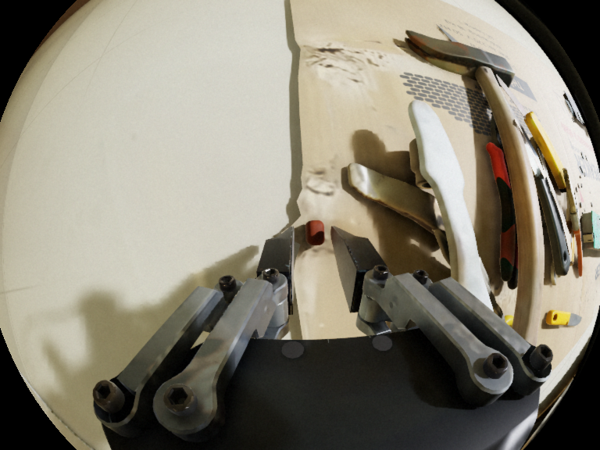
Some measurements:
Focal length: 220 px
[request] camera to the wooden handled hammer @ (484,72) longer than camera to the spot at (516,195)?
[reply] yes
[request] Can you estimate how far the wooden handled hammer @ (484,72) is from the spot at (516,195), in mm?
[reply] 161
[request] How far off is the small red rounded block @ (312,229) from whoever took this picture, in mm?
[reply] 133
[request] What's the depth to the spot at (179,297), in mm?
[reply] 148
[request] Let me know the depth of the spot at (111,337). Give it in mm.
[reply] 140
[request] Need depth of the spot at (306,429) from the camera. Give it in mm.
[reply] 24
